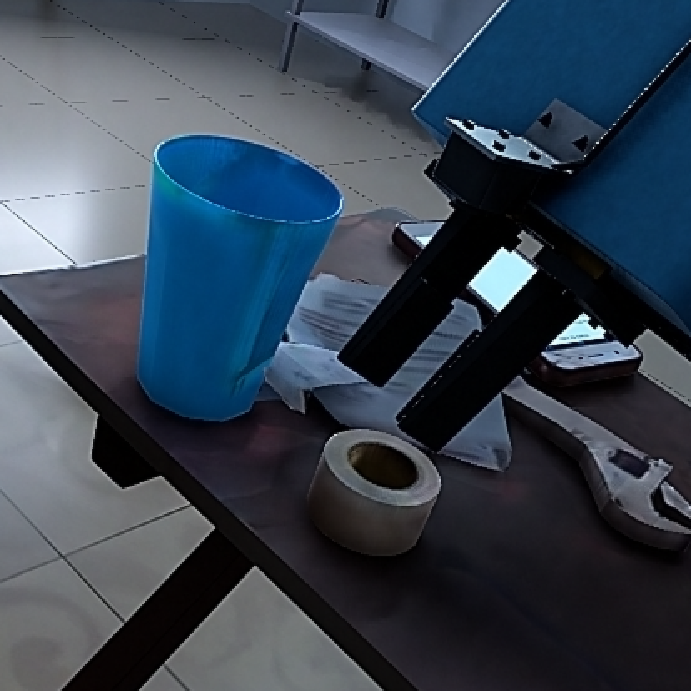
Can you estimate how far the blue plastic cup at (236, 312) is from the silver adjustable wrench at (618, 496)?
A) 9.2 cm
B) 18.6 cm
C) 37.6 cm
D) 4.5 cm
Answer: B) 18.6 cm
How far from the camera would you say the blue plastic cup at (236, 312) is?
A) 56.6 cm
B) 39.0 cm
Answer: B) 39.0 cm
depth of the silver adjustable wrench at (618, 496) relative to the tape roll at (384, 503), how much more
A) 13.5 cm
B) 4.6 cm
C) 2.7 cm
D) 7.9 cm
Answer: D) 7.9 cm
